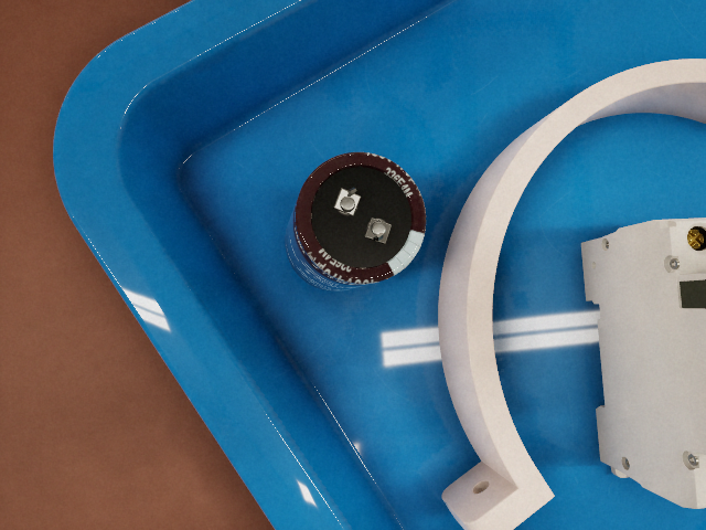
less depth (the white curved bracket at <520, 487> vs the black capacitor at <346, 225>) = the black capacitor
sensor-to-spot at <253, 18> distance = 145 mm
the spot at <185, 465> depth estimate = 165 mm
estimated depth of the spot at <524, 87> = 186 mm
measured distance the white curved bracket at <520, 487> to the black capacitor at <346, 225> = 87 mm
